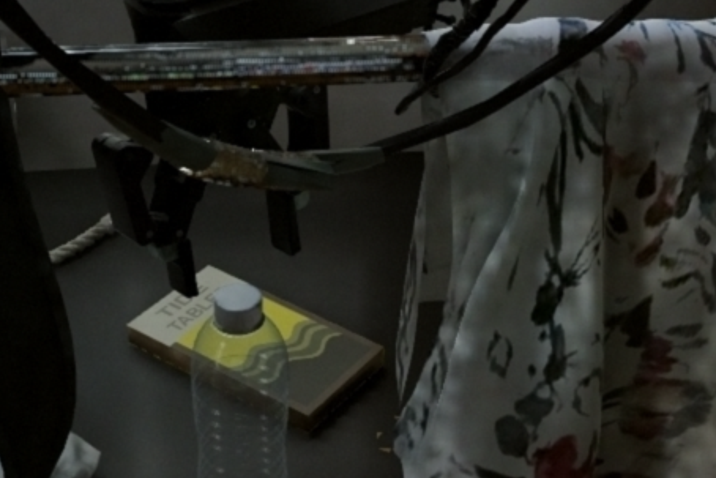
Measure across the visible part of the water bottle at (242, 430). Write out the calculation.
True span: about 5.8 cm
Endpoints: (195, 430), (287, 430)
Apparent span = 287 - 195 = 92 px
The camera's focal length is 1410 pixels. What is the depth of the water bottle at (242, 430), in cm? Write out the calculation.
Distance from the camera = focal length * true span / apparent span = 1410 * 5.8 / 92 = 88.9 cm
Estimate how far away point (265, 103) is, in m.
0.79
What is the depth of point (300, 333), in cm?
111.1
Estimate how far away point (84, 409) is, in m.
1.05
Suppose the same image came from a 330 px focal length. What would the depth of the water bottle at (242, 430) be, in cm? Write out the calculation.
Distance from the camera = focal length * true span / apparent span = 330 * 5.8 / 92 = 20.8 cm
